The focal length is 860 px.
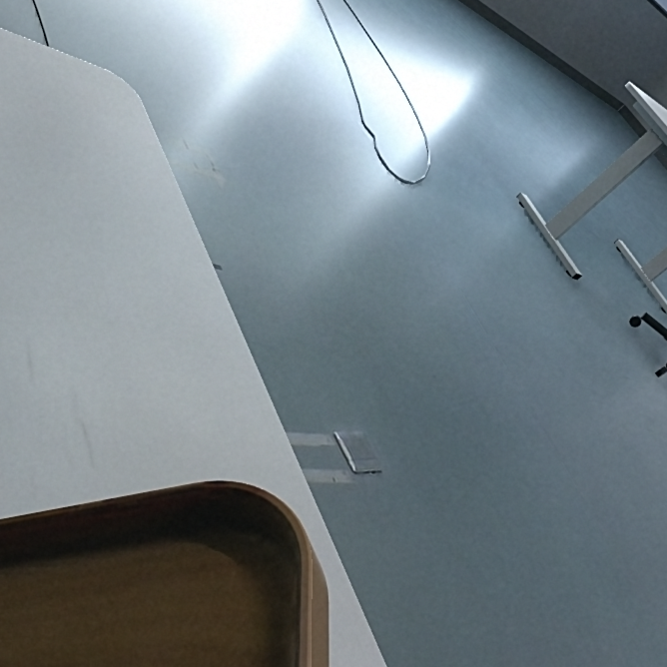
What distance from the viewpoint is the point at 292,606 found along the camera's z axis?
0.208m

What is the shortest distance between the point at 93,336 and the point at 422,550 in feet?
5.054

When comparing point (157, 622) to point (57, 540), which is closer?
point (157, 622)

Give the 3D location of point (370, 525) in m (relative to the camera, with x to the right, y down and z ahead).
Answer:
(0.084, 0.436, 1.940)

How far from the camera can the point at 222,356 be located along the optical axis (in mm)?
688

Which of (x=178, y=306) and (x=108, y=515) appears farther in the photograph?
(x=178, y=306)

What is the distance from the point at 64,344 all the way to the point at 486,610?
1669 millimetres

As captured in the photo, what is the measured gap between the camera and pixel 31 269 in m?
0.607

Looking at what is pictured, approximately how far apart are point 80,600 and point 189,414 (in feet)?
1.279

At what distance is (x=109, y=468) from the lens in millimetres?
533

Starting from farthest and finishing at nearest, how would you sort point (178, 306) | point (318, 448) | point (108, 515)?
1. point (318, 448)
2. point (178, 306)
3. point (108, 515)

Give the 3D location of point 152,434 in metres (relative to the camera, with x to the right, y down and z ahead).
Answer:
(-0.123, 0.069, 0.578)

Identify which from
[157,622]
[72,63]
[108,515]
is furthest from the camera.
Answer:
[72,63]

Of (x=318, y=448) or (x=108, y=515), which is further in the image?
(x=318, y=448)

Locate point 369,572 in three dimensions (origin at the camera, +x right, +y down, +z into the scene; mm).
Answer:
(78, 513, 1831)

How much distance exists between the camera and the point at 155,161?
82.1 centimetres

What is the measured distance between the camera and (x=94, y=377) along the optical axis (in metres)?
0.577

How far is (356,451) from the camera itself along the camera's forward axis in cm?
209.6

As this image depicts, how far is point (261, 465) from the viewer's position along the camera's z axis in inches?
24.86

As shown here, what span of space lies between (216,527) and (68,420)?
0.331 meters

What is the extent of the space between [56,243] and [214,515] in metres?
0.461

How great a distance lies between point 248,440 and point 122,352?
114mm

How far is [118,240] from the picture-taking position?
0.699 meters
